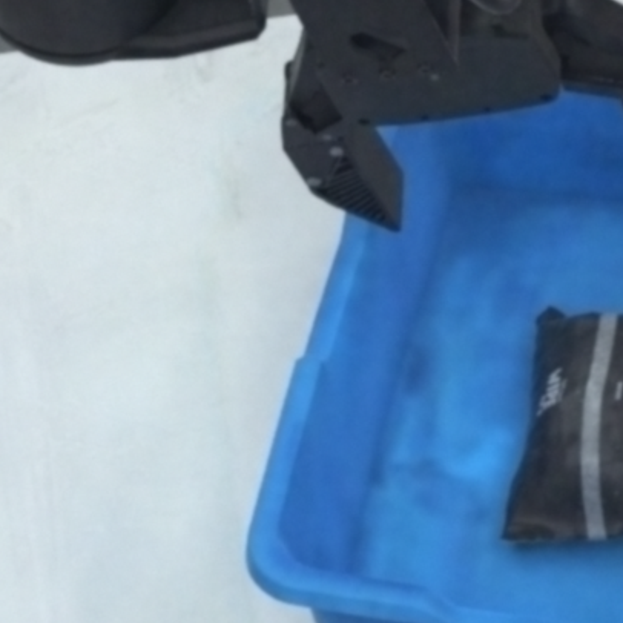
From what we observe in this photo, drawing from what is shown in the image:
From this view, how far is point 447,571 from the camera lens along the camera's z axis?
4.203ft

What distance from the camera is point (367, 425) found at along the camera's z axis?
4.308ft

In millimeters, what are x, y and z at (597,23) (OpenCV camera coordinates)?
(98, -99, 1085)

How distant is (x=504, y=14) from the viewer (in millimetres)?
1066

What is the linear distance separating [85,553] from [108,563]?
1.2cm

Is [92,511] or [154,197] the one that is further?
[154,197]

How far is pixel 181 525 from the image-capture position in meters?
1.311

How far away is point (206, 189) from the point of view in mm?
1444

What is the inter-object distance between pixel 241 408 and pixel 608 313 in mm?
162

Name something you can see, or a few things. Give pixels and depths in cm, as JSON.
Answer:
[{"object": "black packet", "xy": [619, 395], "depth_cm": 129.2}]

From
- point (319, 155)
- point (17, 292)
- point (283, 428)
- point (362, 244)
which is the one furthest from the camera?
point (17, 292)

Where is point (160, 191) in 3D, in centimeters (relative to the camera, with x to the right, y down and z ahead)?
(-6.9, -5.5, 144.6)

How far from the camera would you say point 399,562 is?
4.219 ft

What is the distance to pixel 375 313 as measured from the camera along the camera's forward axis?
132.3cm

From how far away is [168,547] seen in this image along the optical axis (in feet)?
4.279

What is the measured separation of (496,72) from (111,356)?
13.70 inches

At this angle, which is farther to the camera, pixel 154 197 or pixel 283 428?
pixel 154 197

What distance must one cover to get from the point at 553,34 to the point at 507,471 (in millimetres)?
277
